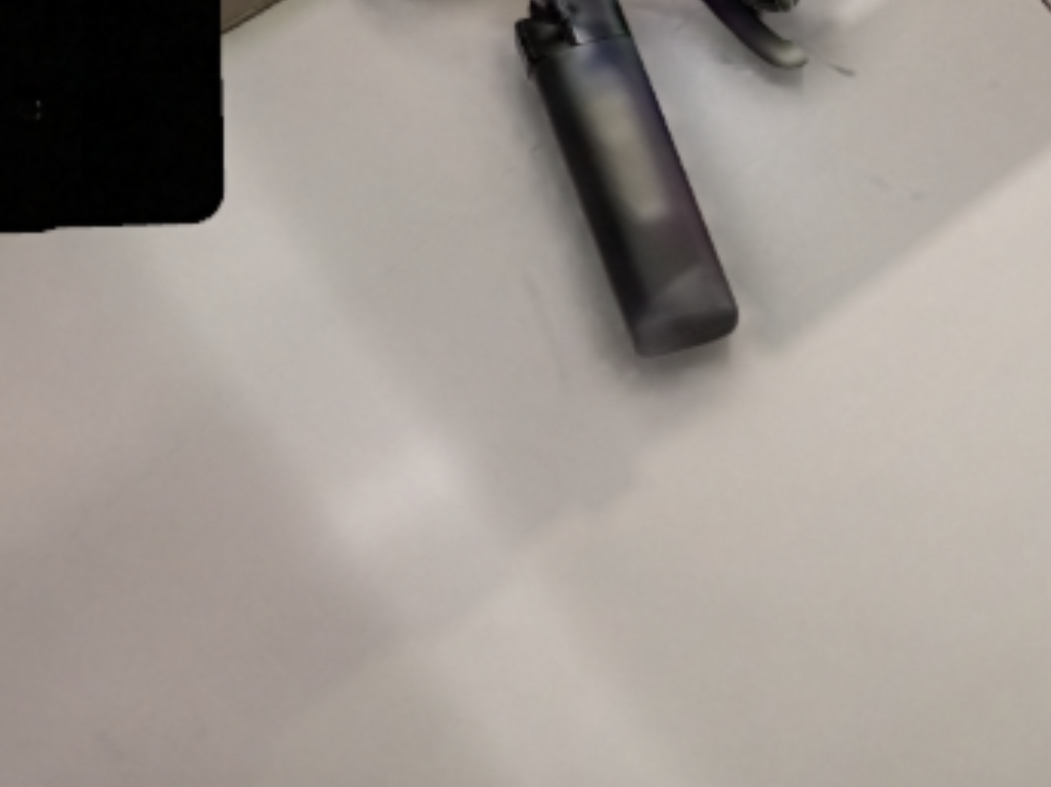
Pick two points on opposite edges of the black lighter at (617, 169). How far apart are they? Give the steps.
Physical size ~ 1.9 cm
Endpoints: (573, 186), (675, 147)
Apparent size = sqrt((675 - 573)**2 + (186 - 147)**2) = 109 px
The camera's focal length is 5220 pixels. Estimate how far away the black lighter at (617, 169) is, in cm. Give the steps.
Depth = focal length * physical size / apparent size = 5220 * 1.9 / 109 = 91.0 cm
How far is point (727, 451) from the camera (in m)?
0.905
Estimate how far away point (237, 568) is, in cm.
88.4
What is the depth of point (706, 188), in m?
0.933
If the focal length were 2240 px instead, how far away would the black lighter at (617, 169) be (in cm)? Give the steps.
Depth = focal length * physical size / apparent size = 2240 * 1.9 / 109 = 39.0 cm
